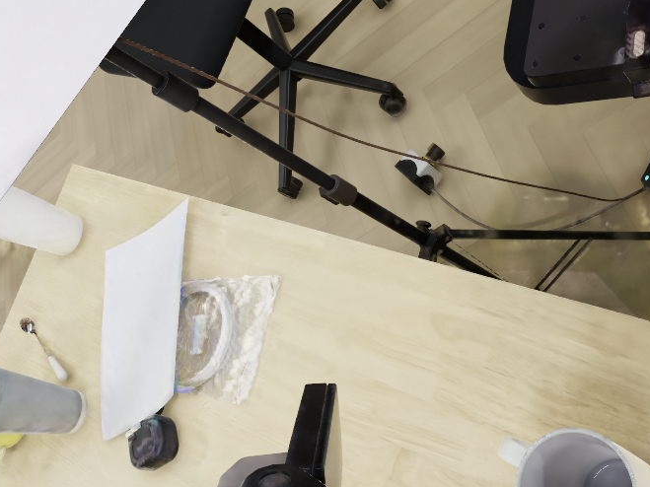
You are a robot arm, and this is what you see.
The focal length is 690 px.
From where the picture was taken, the plastic bag at (219, 326) is about 34.2 in away.
From where the picture was taken, the white mug at (576, 485) is about 20.9 in away.
From where the picture was taken, the white tumbler at (64, 230) is about 44.8 in away.
From where the picture was taken, point (372, 269) is about 30.4 in away.
From where the picture was taken, point (645, 246) is about 49.4 in away.
From where the picture was taken, point (176, 323) is about 36.2 in away.
From the lens, point (54, 285) is about 46.0 in away.
From the viewpoint of this photo, point (458, 165) is 62.7 in away.
